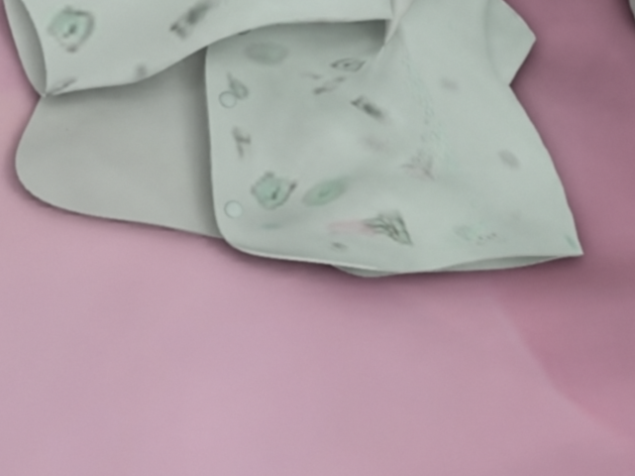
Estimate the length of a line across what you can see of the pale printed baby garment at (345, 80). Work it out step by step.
Real size ≈ 22.6 cm
Opposite edges: (37, 104), (519, 67)
Size in pixels = √((519 - 37)² + (104 - 67)²) = 483 px
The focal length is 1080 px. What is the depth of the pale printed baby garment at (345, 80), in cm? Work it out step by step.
Depth = focal length · real size / size in pixels = 1080 · 22.6 / 483 = 50.5 cm
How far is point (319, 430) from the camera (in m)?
0.424
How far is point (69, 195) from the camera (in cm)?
47.1
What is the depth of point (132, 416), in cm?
42.6
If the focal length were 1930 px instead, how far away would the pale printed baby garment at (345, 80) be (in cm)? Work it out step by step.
Depth = focal length · real size / size in pixels = 1930 · 22.6 / 483 = 90.3 cm
